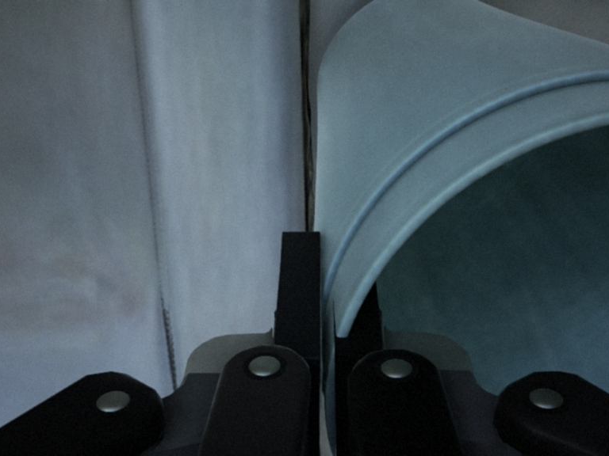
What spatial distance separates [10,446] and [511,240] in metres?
0.155

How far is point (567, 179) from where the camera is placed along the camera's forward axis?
227 mm

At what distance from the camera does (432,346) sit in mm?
131

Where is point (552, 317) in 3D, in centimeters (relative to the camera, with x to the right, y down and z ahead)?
(5.7, 2.1, 20.8)

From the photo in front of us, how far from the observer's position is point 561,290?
21.2cm

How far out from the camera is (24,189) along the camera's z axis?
47.8cm

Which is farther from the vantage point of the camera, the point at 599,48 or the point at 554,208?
the point at 554,208

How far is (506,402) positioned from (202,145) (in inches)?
6.26

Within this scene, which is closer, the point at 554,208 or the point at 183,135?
the point at 554,208

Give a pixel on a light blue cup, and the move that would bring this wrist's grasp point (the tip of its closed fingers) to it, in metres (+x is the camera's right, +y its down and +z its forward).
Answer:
(368, 131), offset (0.007, -0.027, -0.005)

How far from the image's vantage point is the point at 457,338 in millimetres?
208

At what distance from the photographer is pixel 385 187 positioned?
0.441 ft

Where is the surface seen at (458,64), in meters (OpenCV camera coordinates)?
(0.026, -0.028, 0.154)

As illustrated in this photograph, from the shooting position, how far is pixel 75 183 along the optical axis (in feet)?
1.559

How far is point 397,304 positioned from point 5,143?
1.032ft

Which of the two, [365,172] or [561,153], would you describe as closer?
[365,172]

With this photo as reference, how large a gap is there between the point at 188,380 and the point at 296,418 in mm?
22

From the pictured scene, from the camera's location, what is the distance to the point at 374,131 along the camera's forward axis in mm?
154
